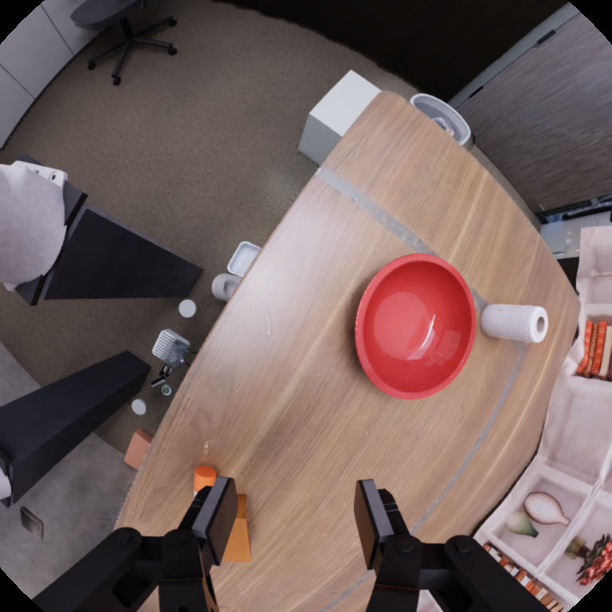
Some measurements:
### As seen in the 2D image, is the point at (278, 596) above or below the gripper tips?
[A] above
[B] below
[B]

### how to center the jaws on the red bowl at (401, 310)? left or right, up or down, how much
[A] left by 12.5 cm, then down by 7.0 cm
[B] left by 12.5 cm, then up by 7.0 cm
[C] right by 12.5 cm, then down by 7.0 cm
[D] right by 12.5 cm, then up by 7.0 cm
[D]

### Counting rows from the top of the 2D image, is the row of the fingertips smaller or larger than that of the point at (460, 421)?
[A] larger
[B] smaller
[A]

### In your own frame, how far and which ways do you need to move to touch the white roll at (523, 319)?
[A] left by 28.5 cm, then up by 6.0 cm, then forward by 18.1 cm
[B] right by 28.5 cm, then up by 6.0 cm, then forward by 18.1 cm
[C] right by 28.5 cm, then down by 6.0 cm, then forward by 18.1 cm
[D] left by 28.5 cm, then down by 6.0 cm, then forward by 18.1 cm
[B]

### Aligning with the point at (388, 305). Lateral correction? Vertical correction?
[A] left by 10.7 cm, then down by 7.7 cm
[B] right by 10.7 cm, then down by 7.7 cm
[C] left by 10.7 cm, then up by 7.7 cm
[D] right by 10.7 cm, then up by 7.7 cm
[D]

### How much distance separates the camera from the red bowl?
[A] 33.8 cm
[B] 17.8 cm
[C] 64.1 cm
[A]

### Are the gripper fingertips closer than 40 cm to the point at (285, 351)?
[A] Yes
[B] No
[A]

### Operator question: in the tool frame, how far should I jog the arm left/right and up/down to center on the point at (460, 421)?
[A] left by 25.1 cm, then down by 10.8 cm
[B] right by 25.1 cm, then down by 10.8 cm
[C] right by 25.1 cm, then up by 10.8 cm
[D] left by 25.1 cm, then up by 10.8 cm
[B]

